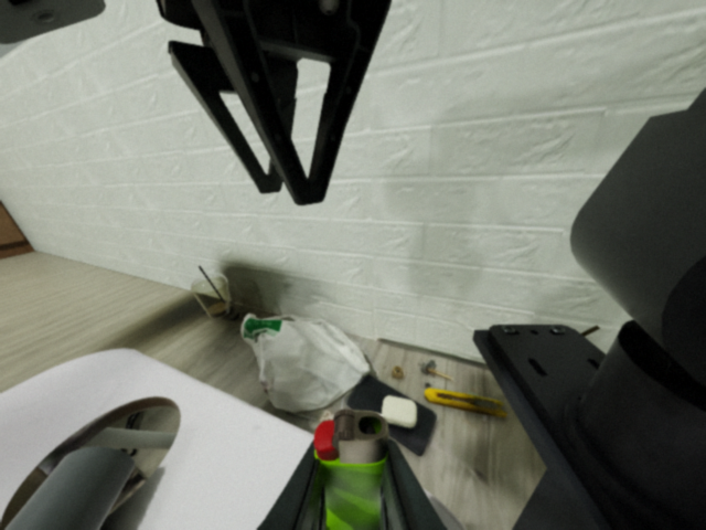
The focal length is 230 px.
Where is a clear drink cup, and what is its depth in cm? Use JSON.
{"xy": [207, 289], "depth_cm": 63.9}
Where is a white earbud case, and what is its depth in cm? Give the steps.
Pixel: (403, 416)
Edge pixels: (381, 408), (416, 415)
Size in pixels = √((416 - 381)² + (415 - 408)²) = 36 px
True size ≈ 5.8 cm
Depth = focal length · true size / size in pixels = 230 · 5.8 / 36 = 37.1 cm
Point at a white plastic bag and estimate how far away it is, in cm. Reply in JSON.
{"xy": [295, 378], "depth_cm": 42.3}
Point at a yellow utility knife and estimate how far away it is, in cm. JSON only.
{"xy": [455, 400], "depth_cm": 41.8}
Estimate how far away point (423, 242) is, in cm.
43.0
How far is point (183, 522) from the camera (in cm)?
11.8
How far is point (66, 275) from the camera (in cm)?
105.9
